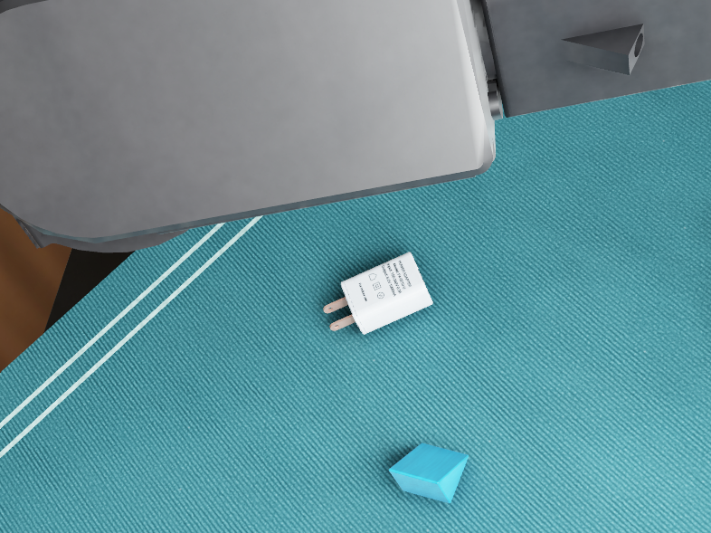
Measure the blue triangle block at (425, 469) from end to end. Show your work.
Real size ≈ 3.3 cm
Opposite edges: (398, 462), (459, 479)
Size in the image = √((459 - 398)² + (479 - 462)²) = 63 px
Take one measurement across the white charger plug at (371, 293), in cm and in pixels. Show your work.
Real size ≈ 3.2 cm
Opposite edges: (362, 272), (385, 324)
Size in the image = √((385 - 362)² + (324 - 272)²) = 57 px
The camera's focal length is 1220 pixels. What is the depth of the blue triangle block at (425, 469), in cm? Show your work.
Depth = focal length × real size / size in the image = 1220 × 3.3 / 63 = 63.9 cm
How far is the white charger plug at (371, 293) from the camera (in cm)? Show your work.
Depth = focal length × real size / size in the image = 1220 × 3.2 / 57 = 68.5 cm
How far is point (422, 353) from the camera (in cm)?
66.5
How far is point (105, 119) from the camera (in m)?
0.37
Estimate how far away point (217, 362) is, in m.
0.69
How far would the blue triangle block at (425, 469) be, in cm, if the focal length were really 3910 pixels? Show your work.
Depth = focal length × real size / size in the image = 3910 × 3.3 / 63 = 204.8 cm
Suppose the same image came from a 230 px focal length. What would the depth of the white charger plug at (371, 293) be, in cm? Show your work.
Depth = focal length × real size / size in the image = 230 × 3.2 / 57 = 12.9 cm
